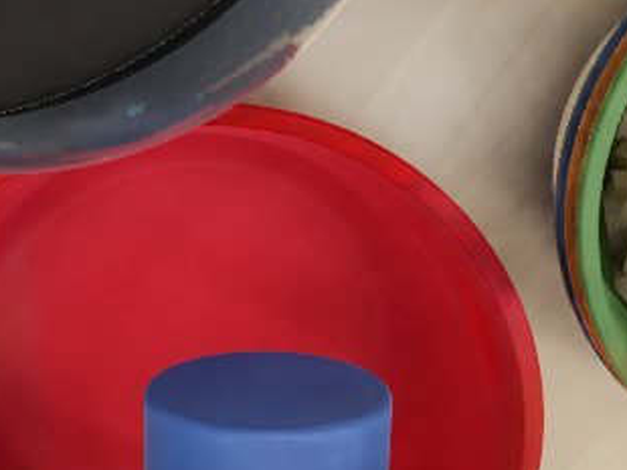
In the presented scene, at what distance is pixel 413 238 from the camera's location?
0.827 ft

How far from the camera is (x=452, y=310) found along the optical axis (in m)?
0.252

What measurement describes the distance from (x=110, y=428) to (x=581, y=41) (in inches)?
6.13

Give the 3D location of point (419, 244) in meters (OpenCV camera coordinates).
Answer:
(0.023, 0.002, 0.250)

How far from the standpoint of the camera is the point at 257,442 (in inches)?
6.21

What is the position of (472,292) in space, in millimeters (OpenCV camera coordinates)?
(32, 12, 229)

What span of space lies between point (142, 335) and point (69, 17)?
221mm

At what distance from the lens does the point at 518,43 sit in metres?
0.283

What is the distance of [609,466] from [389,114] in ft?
0.375

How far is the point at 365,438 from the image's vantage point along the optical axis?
16.5cm

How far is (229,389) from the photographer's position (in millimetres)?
175

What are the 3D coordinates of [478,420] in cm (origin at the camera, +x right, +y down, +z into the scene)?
(3.5, 4.0, 24.4)

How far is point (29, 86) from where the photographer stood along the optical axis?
0.074m

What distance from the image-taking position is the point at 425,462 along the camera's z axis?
0.268 metres

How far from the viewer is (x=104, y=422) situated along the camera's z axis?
11.56 inches
